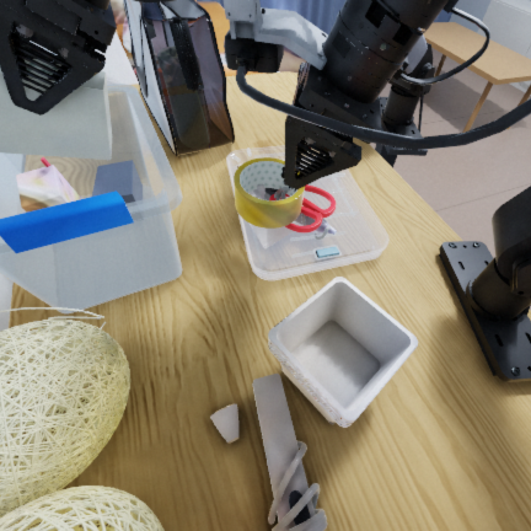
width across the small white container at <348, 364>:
9.8 cm
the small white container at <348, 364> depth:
32.1 cm
